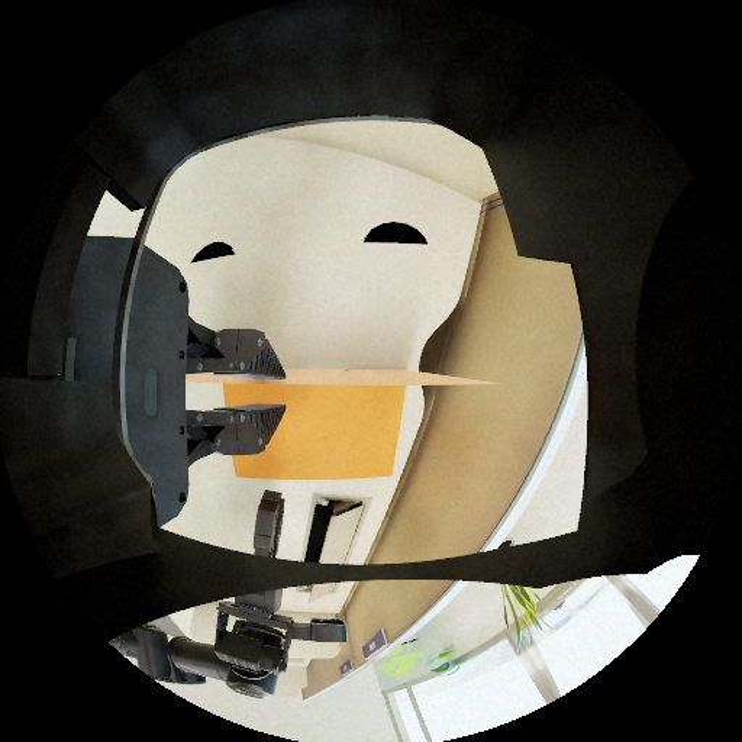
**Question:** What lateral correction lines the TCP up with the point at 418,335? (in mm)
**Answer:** right: 158 mm

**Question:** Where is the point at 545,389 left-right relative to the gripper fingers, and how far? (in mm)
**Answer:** right: 297 mm

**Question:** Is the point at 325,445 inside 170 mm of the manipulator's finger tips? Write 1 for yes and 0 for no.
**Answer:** 0

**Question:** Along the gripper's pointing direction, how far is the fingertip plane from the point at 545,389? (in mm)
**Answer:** 85 mm

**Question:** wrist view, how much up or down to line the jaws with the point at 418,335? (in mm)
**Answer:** up: 102 mm

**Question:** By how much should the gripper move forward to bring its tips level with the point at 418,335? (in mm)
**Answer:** 271 mm

